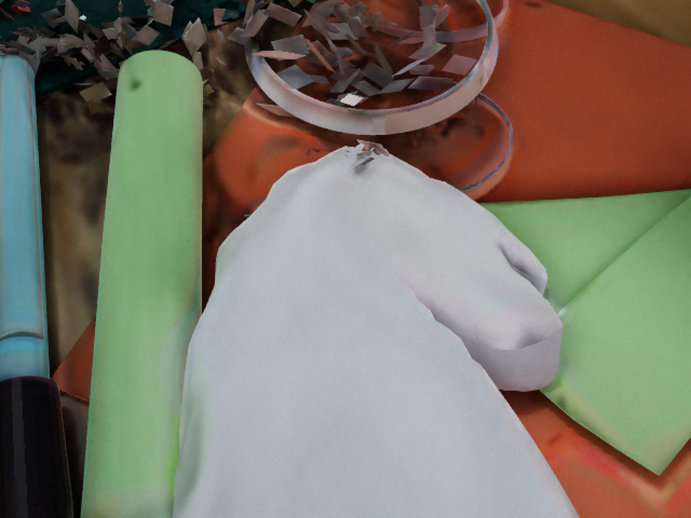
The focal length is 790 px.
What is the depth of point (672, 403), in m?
0.209
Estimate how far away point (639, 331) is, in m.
0.220
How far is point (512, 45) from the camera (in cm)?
28.2
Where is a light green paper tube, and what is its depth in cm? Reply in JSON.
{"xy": [131, 376], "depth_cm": 19.0}
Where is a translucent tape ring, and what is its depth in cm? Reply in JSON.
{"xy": [297, 103], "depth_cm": 25.6}
